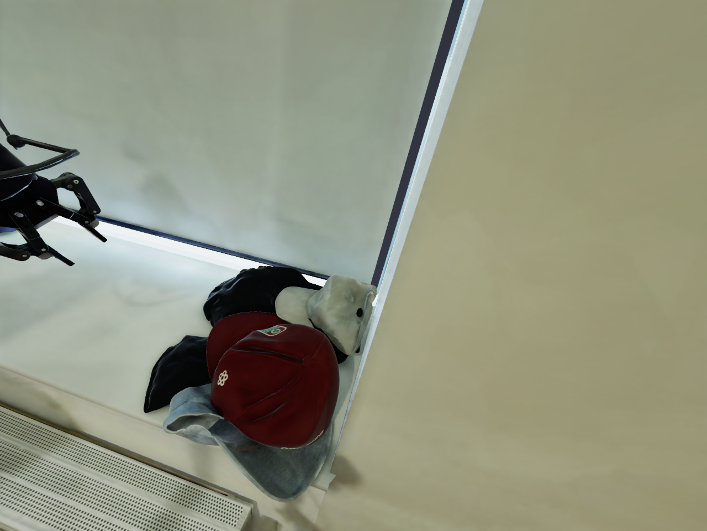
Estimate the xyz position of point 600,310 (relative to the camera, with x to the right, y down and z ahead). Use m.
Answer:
(0.180, 0.032, 0.192)

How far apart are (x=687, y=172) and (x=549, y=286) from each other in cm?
9.2

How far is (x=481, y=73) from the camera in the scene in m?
0.15

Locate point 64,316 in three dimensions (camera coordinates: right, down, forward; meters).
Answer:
(-0.555, 0.097, 0.508)

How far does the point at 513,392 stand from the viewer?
9.53 inches

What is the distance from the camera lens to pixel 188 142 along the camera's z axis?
2.068 ft

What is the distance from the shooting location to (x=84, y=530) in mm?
396

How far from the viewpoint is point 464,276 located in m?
0.20

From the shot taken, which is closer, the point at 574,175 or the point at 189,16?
the point at 574,175

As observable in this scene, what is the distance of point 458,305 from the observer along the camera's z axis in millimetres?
216

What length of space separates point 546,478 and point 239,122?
778 millimetres

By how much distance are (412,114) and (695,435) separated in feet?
1.84

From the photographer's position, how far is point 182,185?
682 mm

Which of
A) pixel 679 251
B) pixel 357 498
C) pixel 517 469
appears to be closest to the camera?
pixel 679 251

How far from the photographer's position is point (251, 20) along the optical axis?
50.4 centimetres

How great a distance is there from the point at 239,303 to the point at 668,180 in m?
0.59

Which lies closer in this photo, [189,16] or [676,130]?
[676,130]
